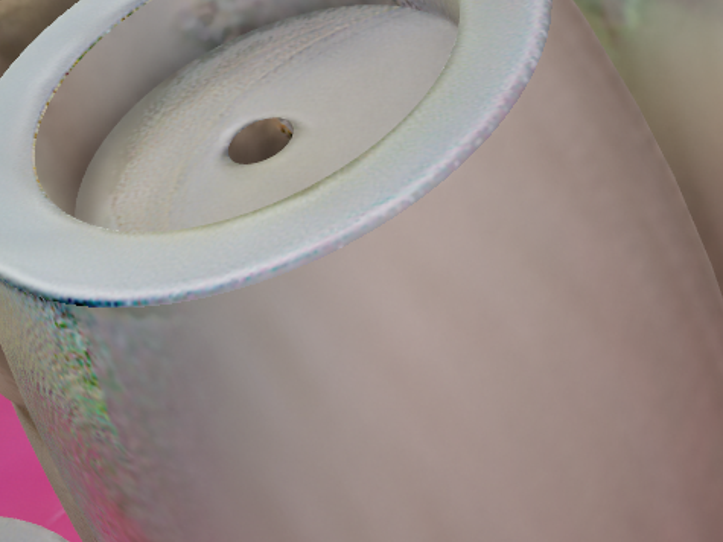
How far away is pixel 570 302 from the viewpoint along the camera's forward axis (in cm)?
39.8

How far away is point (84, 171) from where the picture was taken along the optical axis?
17.77 inches

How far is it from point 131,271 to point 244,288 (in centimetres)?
2.4

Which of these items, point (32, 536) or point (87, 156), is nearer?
point (87, 156)

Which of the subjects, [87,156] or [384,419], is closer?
[384,419]

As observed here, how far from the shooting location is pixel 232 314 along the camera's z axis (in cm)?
37.9

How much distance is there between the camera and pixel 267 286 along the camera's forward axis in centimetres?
37.6

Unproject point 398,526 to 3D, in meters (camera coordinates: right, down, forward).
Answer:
(0.007, 0.046, 0.401)

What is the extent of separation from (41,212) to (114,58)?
5.6cm

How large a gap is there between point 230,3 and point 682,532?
0.143 metres

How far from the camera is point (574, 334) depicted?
400 mm

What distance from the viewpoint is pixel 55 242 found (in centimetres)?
40.5

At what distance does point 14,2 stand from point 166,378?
128 millimetres

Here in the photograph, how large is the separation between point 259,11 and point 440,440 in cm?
11.8

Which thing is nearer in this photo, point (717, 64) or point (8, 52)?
point (717, 64)

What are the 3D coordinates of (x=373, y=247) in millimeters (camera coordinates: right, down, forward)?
(2, -4, 376)

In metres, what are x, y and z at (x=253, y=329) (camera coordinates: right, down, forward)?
(-0.019, 0.010, 0.380)

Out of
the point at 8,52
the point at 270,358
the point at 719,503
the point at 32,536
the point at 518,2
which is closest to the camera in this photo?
the point at 270,358

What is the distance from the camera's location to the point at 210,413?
0.391 m

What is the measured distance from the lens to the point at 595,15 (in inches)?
18.11

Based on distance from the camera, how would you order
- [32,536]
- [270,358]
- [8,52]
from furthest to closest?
[32,536], [8,52], [270,358]

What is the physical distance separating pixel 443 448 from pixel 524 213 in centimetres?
4.4

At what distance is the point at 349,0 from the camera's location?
18.17 inches
